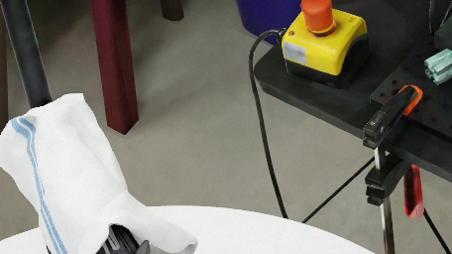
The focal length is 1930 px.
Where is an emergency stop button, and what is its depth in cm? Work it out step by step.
Pixel: (322, 8)
Endpoints: (303, 15), (331, 8)
Apparent size = √((331 - 303)² + (15 - 8)²) = 29 px
Actual size ≈ 3.5 cm
Depth = focal length · actual size / apparent size = 1930 · 3.5 / 29 = 232.9 cm
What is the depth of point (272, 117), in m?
3.47
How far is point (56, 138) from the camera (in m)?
2.14
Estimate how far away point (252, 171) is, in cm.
337.7
